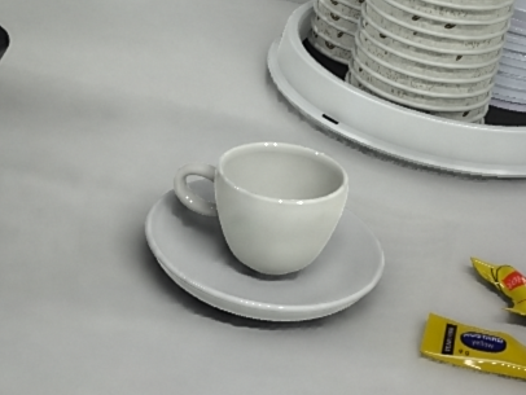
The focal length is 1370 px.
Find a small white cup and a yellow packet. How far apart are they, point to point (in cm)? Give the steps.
Small white cup: at (263, 224), depth: about 63.2 cm
Yellow packet: at (474, 355), depth: about 63.5 cm
Gap in the image plane: about 11.5 cm
Depth gap = 63.5 - 63.2 = 0.3 cm
Distance = sqrt(gap in the image plane^2 + depth gap^2) = sqrt(11.5^2 + 0.3^2) = 11.5 cm
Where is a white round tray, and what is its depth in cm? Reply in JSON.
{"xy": [373, 117], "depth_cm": 81.4}
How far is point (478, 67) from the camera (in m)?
0.81
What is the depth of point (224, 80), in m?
0.88
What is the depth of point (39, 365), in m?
0.58
